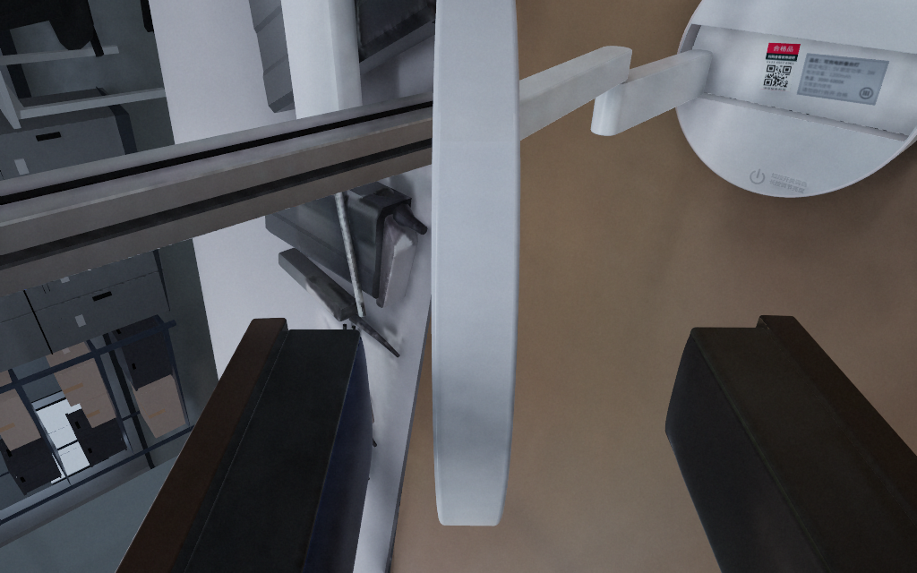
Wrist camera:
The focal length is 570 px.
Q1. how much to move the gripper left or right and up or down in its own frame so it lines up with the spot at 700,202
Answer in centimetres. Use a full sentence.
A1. Move the gripper 14.4 cm to the right and 8.9 cm down.

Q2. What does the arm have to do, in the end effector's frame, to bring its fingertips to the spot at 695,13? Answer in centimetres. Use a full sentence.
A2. It's 11.1 cm to the right, 2.2 cm up and 25.0 cm forward in the gripper's frame.

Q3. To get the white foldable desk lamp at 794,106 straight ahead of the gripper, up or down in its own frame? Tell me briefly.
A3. Go down.

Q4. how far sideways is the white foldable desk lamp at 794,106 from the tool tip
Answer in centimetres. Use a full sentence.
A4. Seen from the wrist camera, the white foldable desk lamp at 794,106 is offset from the fingertips by 15.7 cm to the right.

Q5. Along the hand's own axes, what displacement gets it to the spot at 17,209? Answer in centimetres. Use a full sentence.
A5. Move 21.4 cm to the left, 5.3 cm down and 17.7 cm forward.

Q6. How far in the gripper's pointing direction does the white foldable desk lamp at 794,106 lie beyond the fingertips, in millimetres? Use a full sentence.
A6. Depth-wise, along the approach, the white foldable desk lamp at 794,106 lies in front of the fingers by 219 mm.

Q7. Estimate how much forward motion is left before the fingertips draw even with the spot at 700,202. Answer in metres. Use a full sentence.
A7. The forward distance from the fingertips along the gripper's axis to the spot at 700,202 is 0.268 m.

